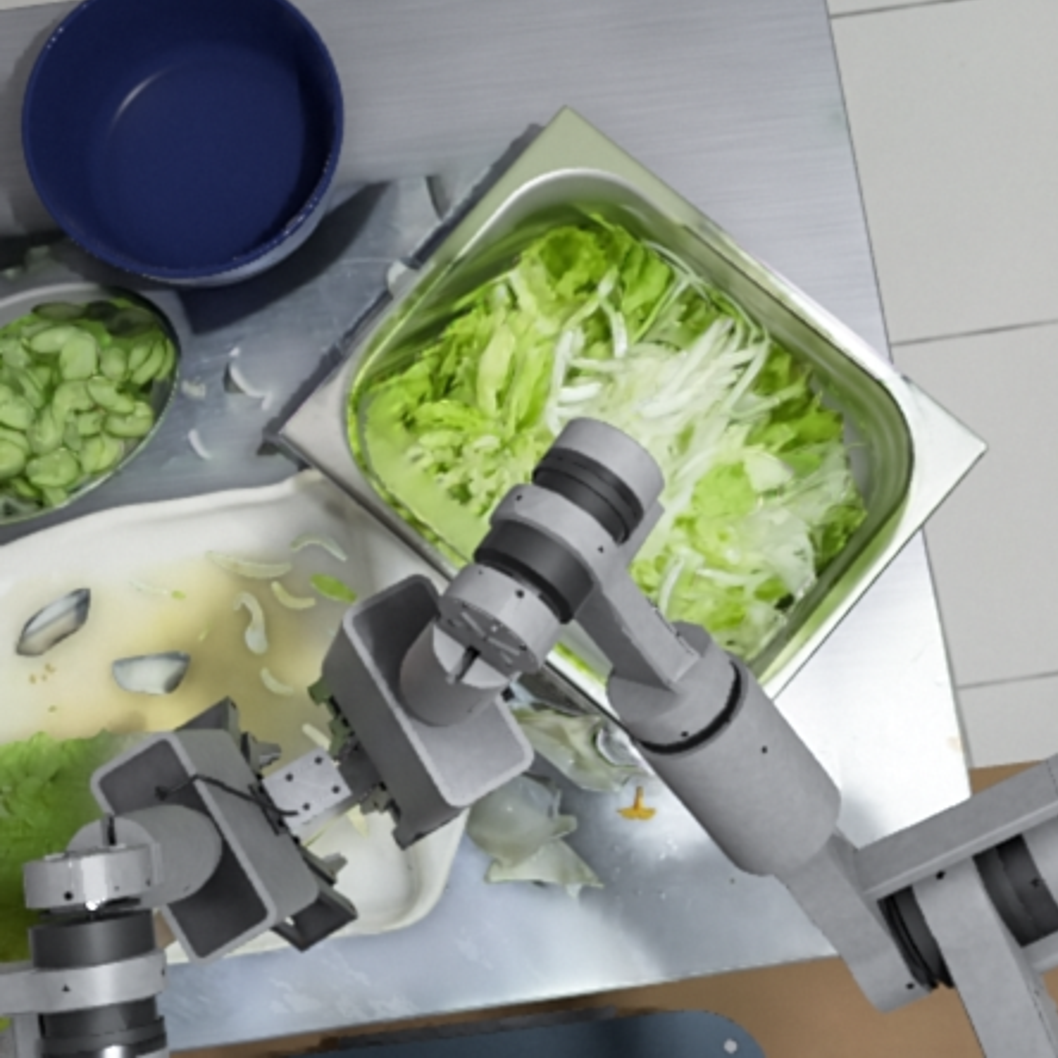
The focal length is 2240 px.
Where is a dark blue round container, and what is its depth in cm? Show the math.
Pixel: (132, 151)
Endpoints: (22, 123), (342, 123)
Apparent span = 342 − 22 = 320 px
Actual span ≈ 19.5 cm
Distance from the camera = focal length × actual span ÷ apparent span = 2240 × 19.5 ÷ 320 = 136.5 cm
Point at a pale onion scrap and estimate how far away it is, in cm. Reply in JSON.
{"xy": [508, 837], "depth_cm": 135.9}
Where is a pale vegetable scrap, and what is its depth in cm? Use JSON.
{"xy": [575, 747], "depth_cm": 136.6}
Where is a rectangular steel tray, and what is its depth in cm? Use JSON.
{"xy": [911, 432], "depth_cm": 130.6}
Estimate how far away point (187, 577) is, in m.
1.388
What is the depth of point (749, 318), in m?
1.365
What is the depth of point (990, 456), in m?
2.297
